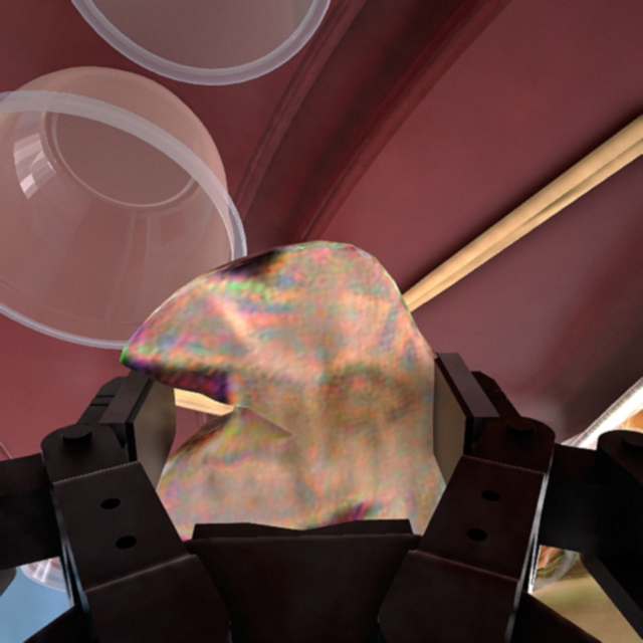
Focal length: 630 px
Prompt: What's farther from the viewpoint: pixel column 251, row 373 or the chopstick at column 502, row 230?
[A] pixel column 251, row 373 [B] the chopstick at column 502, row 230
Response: B

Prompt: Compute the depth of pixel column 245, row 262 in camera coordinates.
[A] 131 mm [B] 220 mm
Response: A

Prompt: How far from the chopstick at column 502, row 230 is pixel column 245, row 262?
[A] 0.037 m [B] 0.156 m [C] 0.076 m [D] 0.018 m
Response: B

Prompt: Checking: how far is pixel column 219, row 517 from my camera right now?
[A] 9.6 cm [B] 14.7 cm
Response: B

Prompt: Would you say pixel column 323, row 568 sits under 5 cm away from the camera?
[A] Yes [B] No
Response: B

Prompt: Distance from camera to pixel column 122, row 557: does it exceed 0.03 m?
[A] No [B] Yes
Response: B

